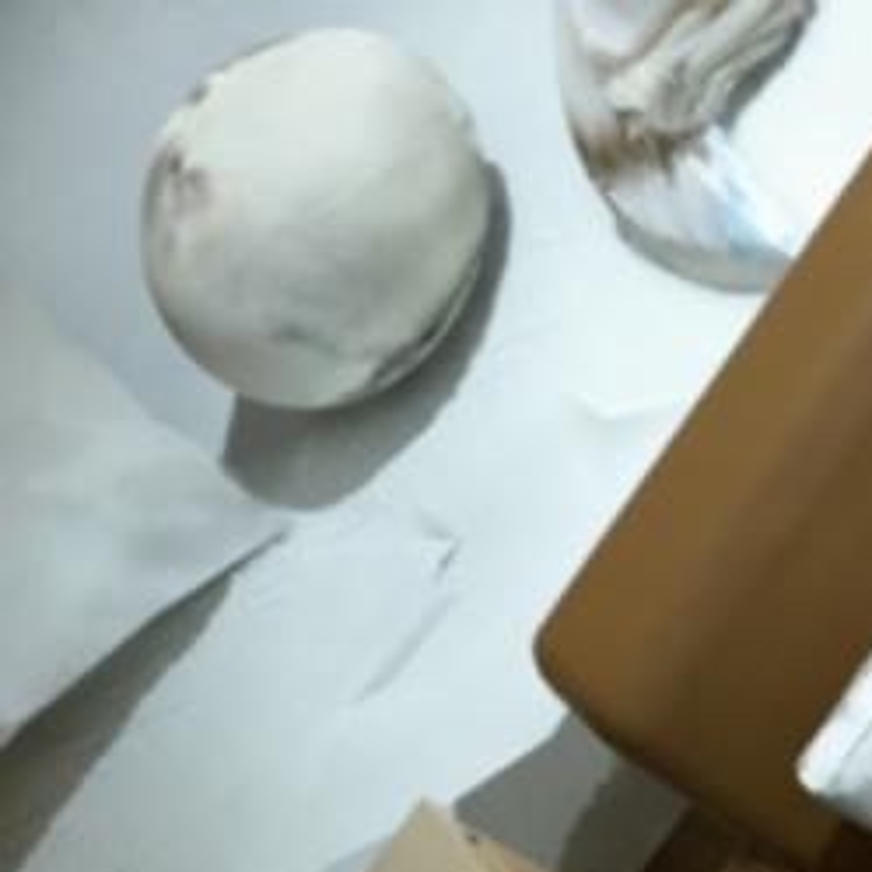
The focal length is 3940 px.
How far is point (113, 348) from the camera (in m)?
3.688
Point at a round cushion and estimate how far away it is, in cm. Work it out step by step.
Location: (271, 211)
Edge pixels: (315, 28), (315, 405)
Size in the image = 405 - 28 = 377 px
Actual size ≈ 30.9 cm
Depth = focal length × actual size / size in the image = 3940 × 30.9 / 377 = 322.9 cm
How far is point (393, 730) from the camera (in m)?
3.089
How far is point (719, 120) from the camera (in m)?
3.112
